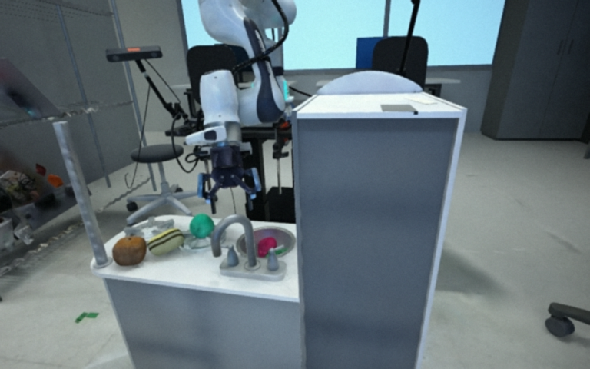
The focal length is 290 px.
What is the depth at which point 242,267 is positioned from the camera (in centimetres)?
67.6

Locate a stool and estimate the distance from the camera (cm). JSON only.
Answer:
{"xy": [167, 151], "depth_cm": 176.2}

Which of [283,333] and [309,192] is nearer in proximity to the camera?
[309,192]

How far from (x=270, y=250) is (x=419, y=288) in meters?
0.316

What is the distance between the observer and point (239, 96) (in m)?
0.737

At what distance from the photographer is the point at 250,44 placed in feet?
2.309

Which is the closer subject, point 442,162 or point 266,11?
point 442,162

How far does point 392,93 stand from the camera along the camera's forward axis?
2.258ft

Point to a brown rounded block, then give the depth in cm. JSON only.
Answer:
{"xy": [128, 254], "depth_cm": 70.1}

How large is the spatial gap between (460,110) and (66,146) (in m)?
0.746

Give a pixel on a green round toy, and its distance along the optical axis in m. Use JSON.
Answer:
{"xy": [199, 231], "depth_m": 0.776}

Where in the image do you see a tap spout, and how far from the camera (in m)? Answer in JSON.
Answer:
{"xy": [217, 229], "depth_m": 0.580}

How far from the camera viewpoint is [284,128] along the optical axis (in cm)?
96.0

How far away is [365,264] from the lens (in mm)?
555

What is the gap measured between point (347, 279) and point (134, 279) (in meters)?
0.496

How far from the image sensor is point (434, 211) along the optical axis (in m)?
0.490

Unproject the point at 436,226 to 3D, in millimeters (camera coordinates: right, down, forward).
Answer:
(245, 72, 499)

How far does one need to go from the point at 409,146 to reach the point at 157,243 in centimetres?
63.3

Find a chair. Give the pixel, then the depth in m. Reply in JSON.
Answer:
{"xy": [557, 319], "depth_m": 1.001}

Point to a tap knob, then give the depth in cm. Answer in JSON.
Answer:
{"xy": [232, 263], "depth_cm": 67.6}

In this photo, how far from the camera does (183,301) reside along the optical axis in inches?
27.01

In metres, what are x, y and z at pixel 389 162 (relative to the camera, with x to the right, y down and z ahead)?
(0.156, -0.036, 0.474)

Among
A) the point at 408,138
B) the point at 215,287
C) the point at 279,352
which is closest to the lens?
the point at 408,138
